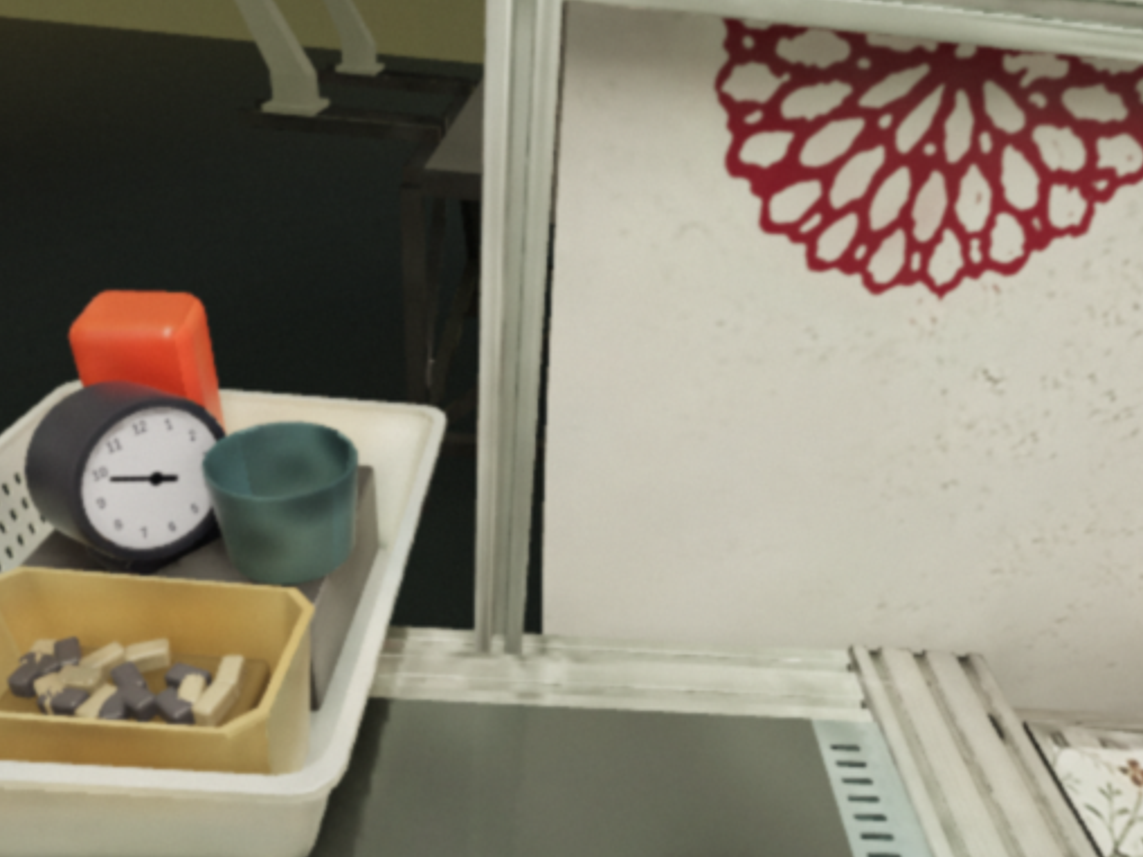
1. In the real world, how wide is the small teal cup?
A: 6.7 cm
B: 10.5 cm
A: 6.7 cm
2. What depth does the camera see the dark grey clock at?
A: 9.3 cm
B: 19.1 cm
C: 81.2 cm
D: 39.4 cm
D: 39.4 cm
